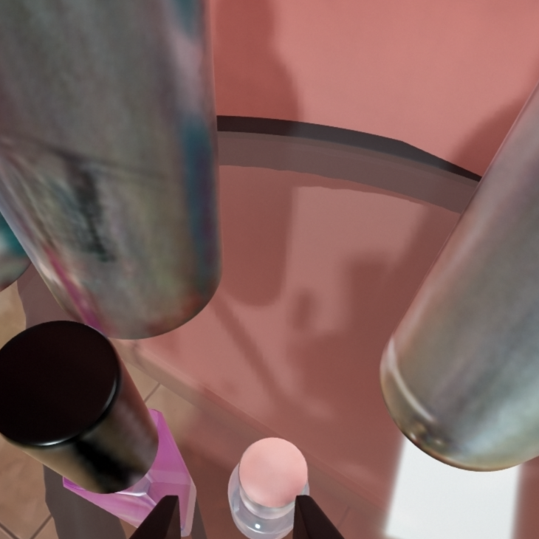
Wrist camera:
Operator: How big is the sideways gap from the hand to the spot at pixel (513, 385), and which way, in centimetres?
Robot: Right by 6.6 centimetres
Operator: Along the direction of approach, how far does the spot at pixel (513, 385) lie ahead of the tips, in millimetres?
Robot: 22 millimetres
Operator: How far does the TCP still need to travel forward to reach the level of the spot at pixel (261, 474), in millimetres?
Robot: 13 millimetres
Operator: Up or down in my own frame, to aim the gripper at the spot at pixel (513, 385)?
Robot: Up
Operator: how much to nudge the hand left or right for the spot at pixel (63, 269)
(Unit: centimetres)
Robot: Left by 5.5 centimetres
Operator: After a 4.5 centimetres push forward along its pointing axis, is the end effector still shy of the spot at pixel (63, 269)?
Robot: Yes
